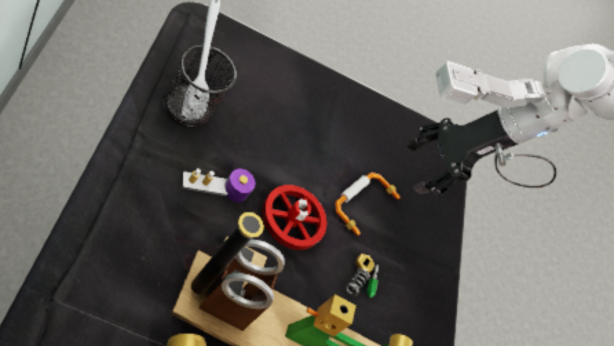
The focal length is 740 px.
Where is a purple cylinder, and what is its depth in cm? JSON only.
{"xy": [240, 181], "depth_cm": 108.4}
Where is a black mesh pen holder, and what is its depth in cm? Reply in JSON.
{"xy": [174, 104], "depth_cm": 115.6}
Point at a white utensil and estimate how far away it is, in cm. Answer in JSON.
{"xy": [214, 10], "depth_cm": 109.8}
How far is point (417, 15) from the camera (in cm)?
279.1
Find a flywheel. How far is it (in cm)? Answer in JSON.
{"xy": [292, 214], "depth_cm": 109.0}
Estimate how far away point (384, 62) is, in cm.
256.1
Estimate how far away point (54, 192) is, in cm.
182.6
